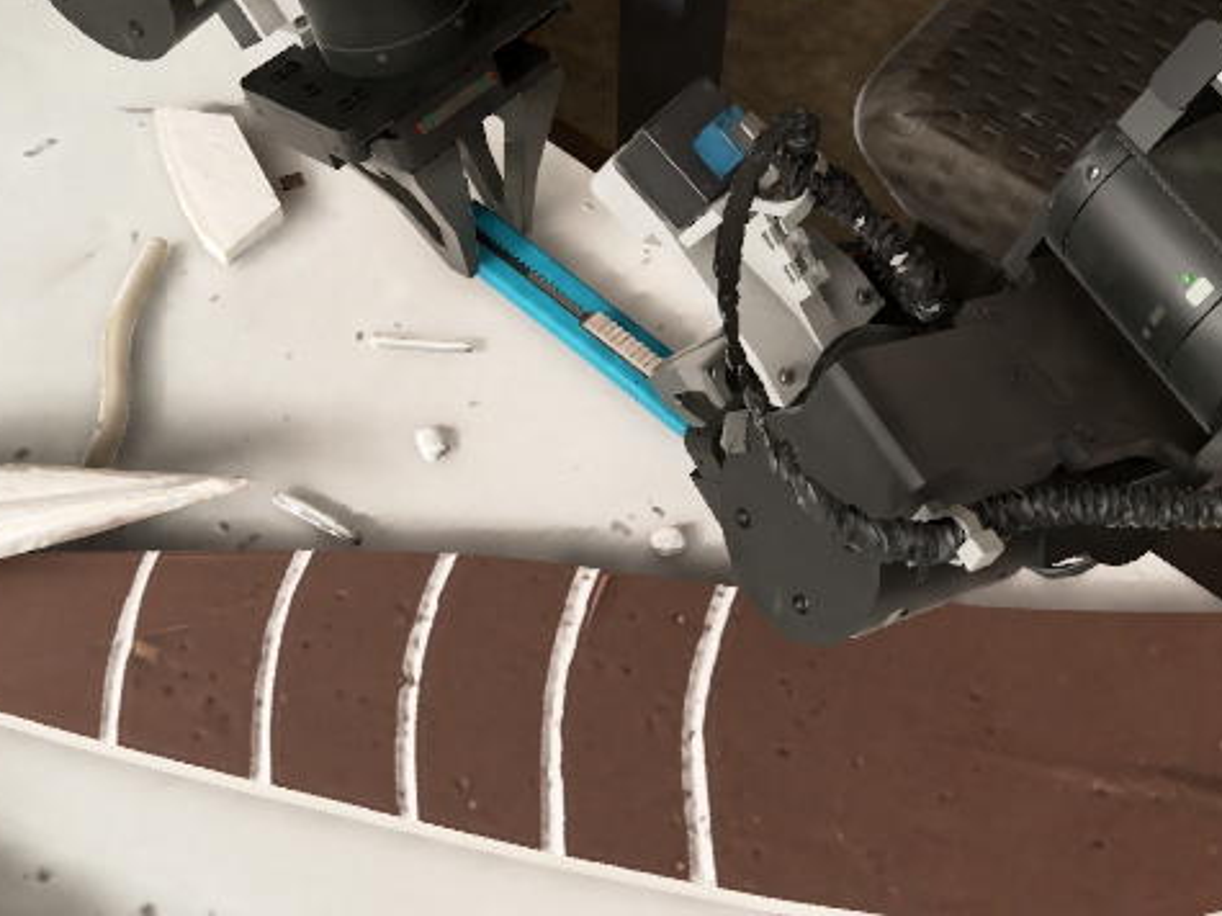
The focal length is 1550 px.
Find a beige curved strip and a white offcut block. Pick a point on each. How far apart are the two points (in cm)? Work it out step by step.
Beige curved strip: at (117, 379), depth ≈ 55.2 cm
White offcut block: at (219, 199), depth ≈ 59.7 cm
Difference across the image ≈ 7.3 cm
Depth difference = 59.7 - 55.2 = 4.5 cm
Straight-line distance = √(difference across the image² + depth difference²) = √(7.3² + 4.5²) = 8.6 cm
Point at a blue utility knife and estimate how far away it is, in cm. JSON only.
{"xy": [631, 364], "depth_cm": 57.1}
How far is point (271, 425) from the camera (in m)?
0.56
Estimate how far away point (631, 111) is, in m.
0.90
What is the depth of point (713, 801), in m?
0.48
